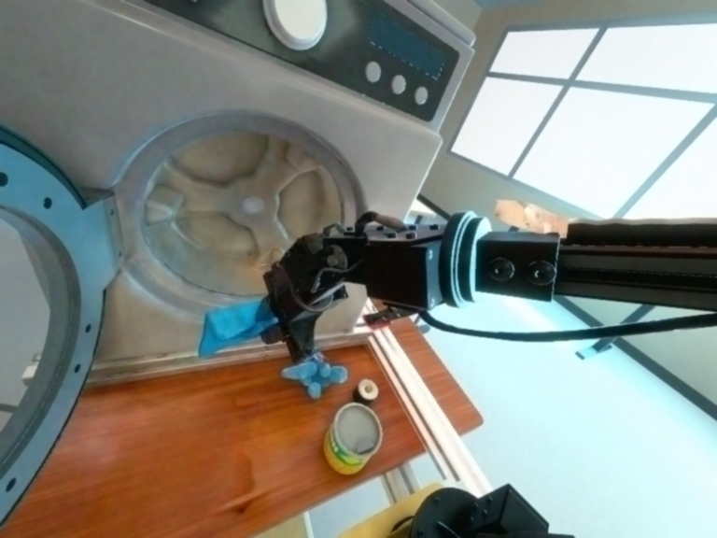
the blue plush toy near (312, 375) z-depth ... 39 cm
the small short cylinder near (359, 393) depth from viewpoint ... 40 cm
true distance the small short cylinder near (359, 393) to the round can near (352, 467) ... 10 cm
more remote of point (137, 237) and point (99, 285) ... point (137, 237)
